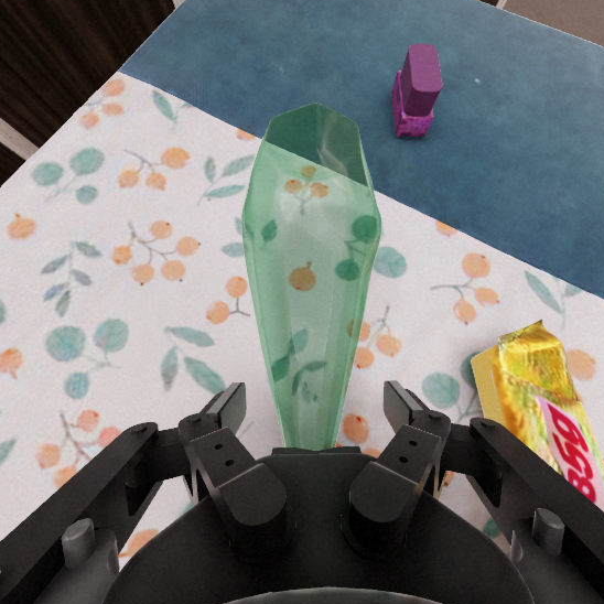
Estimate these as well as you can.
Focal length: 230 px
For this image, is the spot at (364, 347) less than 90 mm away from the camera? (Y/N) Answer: N.
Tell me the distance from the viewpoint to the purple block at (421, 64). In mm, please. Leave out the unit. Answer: 229
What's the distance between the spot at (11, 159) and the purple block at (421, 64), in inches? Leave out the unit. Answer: 34.7
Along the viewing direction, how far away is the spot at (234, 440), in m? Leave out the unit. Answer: 0.073
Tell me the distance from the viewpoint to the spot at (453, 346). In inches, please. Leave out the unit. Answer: 7.5
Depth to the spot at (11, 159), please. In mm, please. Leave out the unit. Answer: 619
